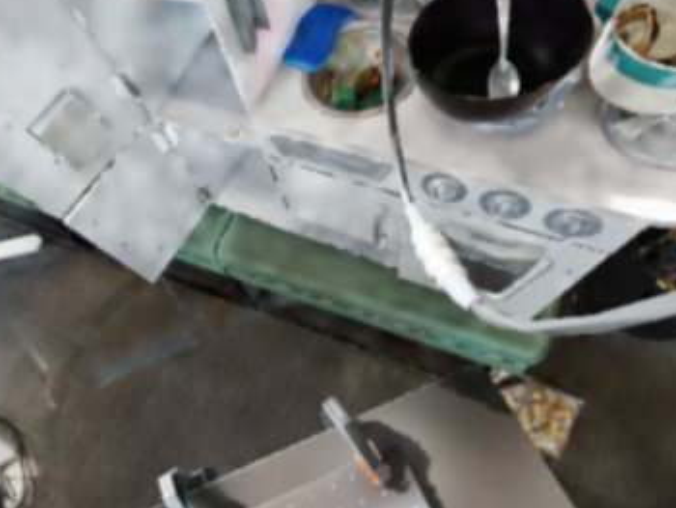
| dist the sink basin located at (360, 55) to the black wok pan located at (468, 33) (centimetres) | 16.8 |
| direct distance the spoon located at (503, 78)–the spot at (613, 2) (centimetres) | 10.7 |
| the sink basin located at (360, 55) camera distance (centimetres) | 63.4 |
